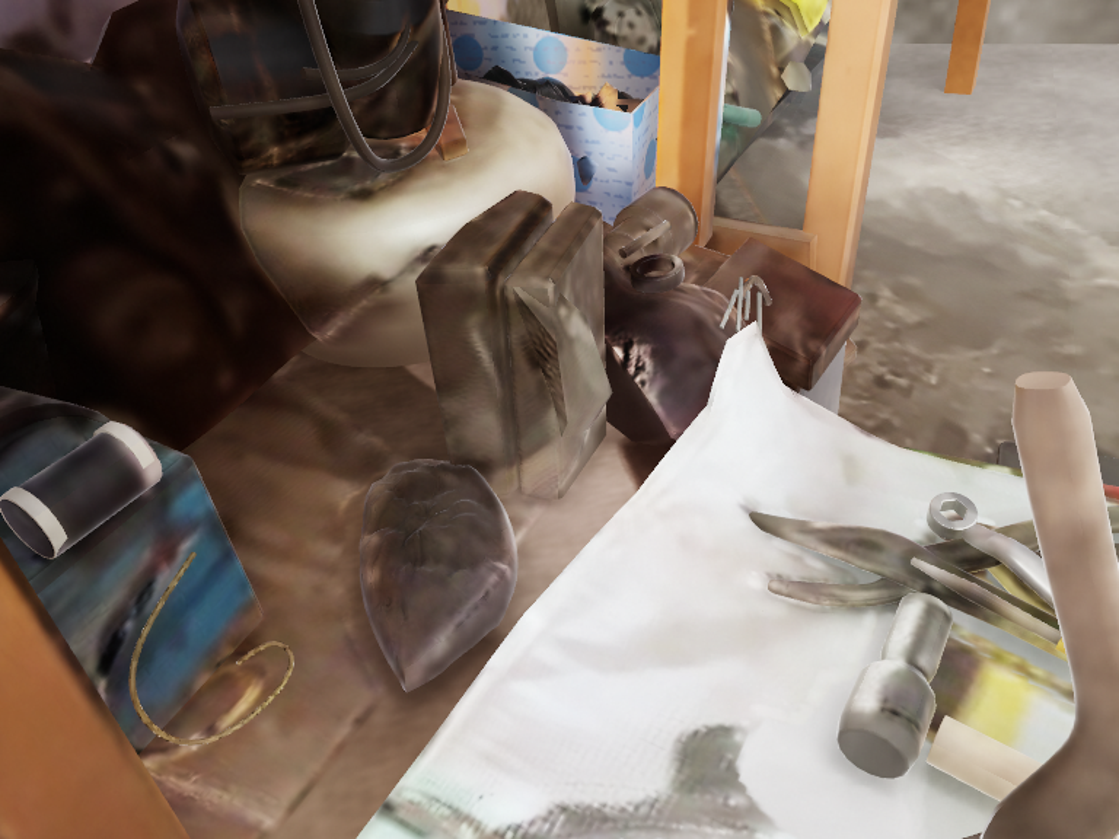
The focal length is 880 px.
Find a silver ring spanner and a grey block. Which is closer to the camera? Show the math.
Silver ring spanner: at (1027, 564), depth ~ 37.5 cm
Grey block: at (548, 354), depth ~ 52.7 cm
Depths: 37.5 < 52.7
Answer: silver ring spanner
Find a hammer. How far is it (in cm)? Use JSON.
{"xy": [872, 720], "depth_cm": 32.6}
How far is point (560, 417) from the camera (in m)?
0.564
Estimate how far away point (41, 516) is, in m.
0.391
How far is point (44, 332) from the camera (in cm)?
59.7
